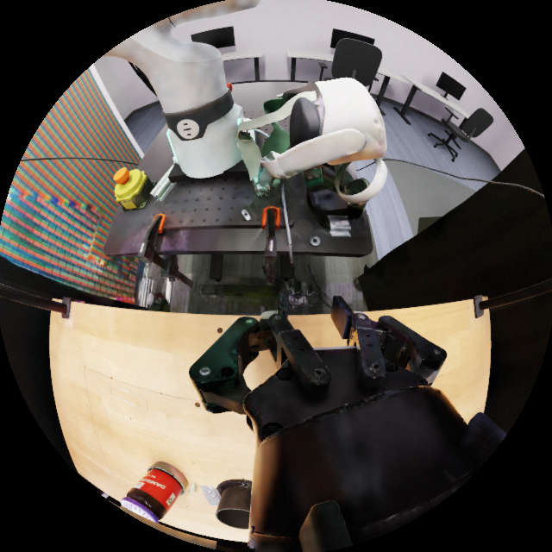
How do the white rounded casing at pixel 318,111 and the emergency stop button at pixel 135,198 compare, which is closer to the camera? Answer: white rounded casing
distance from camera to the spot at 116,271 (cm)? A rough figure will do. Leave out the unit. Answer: 83
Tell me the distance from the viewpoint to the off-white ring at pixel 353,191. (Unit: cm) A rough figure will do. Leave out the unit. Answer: 28
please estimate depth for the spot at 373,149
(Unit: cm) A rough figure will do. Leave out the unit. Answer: 17
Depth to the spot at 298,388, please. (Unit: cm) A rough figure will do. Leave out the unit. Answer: 7
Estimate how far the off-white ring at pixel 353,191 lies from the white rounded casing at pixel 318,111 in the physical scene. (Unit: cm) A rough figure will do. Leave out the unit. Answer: 16
